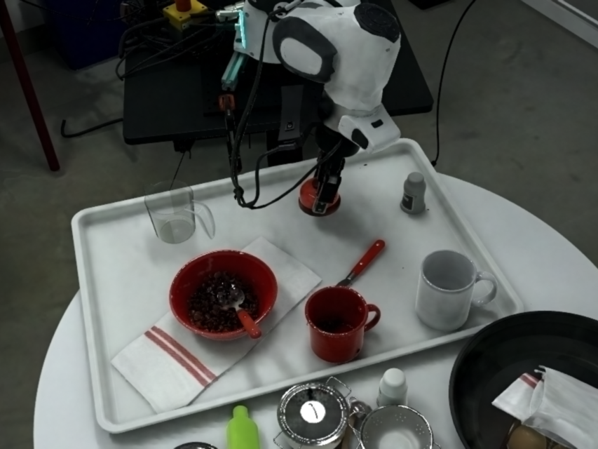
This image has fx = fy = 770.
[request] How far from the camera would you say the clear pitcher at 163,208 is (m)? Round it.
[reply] 1.3
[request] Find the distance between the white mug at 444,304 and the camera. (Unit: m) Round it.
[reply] 1.1
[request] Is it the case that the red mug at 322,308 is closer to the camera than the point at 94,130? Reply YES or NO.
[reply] YES
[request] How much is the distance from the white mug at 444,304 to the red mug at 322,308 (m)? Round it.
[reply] 0.2
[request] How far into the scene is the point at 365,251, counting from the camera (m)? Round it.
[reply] 1.3
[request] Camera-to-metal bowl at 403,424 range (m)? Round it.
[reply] 1.1
